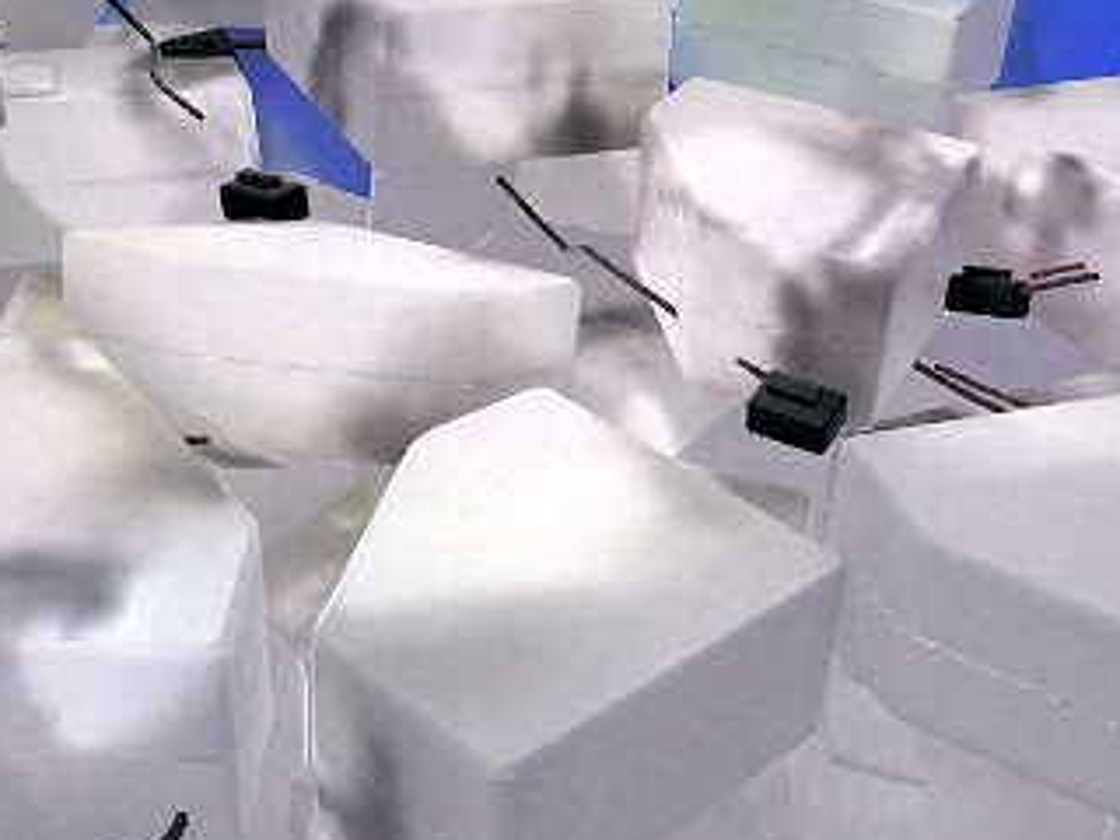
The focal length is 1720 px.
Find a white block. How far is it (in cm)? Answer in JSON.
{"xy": [463, 61], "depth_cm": 24.6}
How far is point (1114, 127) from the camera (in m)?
0.262
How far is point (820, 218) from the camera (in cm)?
22.5
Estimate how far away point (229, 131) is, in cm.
26.1
